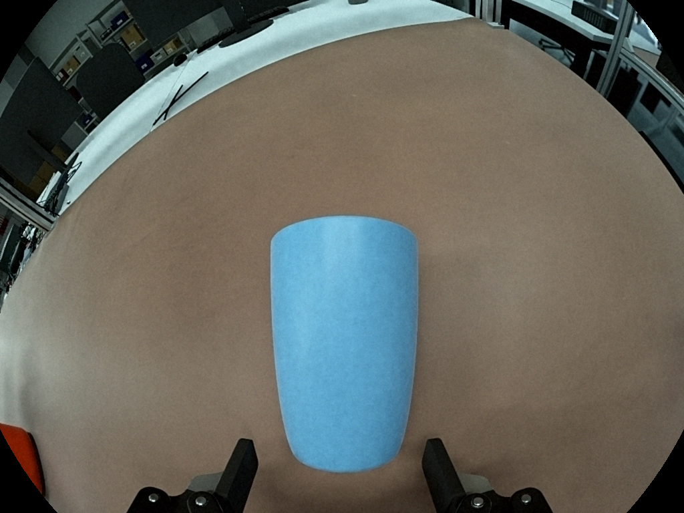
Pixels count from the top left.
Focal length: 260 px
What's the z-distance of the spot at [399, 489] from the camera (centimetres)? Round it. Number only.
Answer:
11
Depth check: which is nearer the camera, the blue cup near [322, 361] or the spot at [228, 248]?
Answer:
blue cup near [322, 361]
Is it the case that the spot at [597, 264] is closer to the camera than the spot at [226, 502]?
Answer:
No
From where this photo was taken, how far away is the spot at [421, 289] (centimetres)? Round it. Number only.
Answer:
17
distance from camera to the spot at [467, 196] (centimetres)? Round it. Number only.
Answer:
19
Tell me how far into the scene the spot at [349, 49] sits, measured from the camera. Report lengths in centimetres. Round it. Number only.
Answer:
34
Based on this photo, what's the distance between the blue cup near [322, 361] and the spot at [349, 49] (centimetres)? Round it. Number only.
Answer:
45
